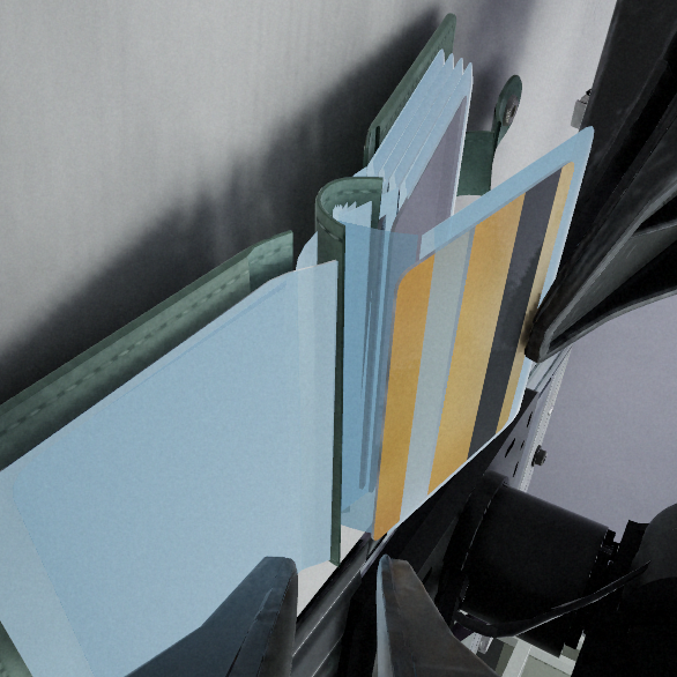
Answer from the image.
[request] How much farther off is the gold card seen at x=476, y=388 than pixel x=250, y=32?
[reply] It's 61 millimetres deeper.
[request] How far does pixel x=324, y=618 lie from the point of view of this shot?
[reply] Around 296 millimetres.
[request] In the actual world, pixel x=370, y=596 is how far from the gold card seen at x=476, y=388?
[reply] Around 144 millimetres, point to point.
